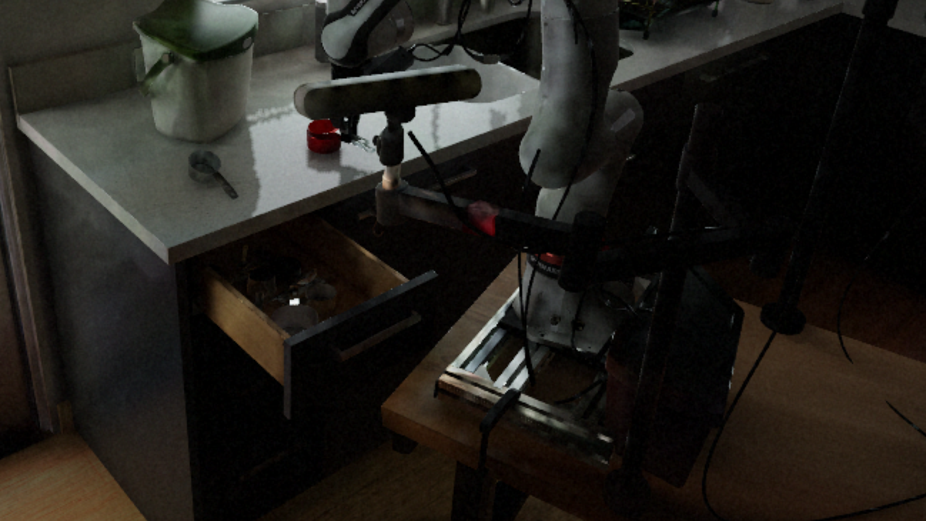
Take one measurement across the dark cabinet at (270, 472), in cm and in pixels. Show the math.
Physical span: about 30.9 cm
Opposite edges: (202, 511), (322, 443)
Span in the image = sqrt((322 - 202)^2 + (511 - 443)^2) = 138 px
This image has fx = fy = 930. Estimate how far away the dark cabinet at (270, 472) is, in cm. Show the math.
Distance from the camera = focal length * physical span / span in the image = 930 * 30.9 / 138 = 208.2 cm
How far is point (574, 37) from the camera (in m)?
1.31
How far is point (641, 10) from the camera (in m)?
2.70
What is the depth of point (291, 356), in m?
1.45
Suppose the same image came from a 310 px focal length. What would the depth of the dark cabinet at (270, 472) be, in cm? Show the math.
Distance from the camera = focal length * physical span / span in the image = 310 * 30.9 / 138 = 69.4 cm
